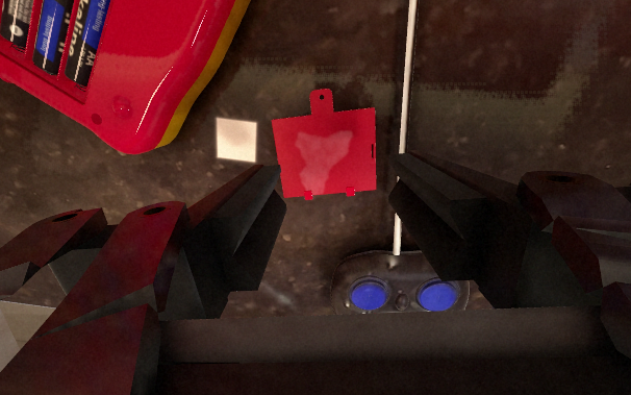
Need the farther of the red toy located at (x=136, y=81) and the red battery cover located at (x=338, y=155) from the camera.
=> Probably the red battery cover.
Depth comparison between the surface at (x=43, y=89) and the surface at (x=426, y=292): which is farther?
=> The surface at (x=426, y=292) is the farther one.
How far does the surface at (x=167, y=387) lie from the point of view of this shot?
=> The camera is 2.0 centimetres from the surface at (x=167, y=387).
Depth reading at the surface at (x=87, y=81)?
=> 11.1 centimetres, roughly.
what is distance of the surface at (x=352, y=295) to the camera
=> It's about 15.2 centimetres away.
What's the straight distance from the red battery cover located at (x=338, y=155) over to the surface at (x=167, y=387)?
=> About 13.2 centimetres apart.
